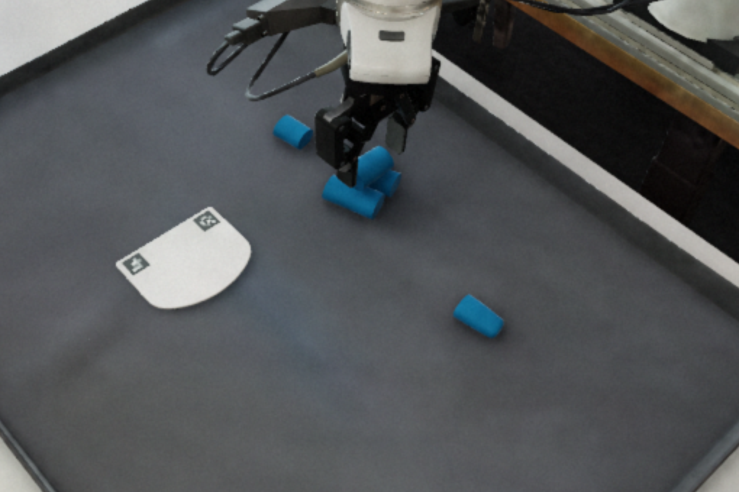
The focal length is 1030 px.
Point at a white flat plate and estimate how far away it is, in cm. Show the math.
Position in the image: (174, 275)
Endpoints: (141, 293), (240, 233)
Size in the image = √((240 - 141)² + (293 - 233)²) = 116 px
True size ≈ 11.9 cm
Depth = focal length × true size / size in the image = 1030 × 11.9 / 116 = 105.7 cm
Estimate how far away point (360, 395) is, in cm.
93.2
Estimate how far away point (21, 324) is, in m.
0.975
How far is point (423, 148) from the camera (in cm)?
113.0
